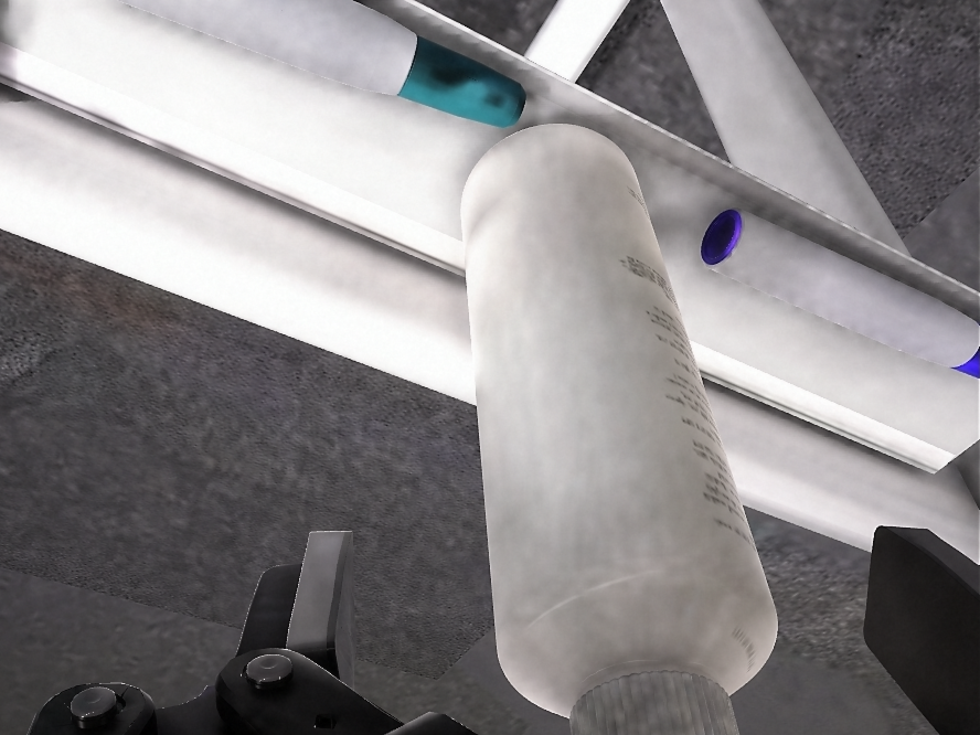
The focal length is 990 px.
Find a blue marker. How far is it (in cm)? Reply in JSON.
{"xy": [847, 305], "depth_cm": 27.7}
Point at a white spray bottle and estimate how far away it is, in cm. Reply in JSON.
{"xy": [610, 585], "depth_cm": 15.5}
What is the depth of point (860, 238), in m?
0.274
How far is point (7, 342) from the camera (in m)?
1.327
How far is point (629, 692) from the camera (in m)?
0.152
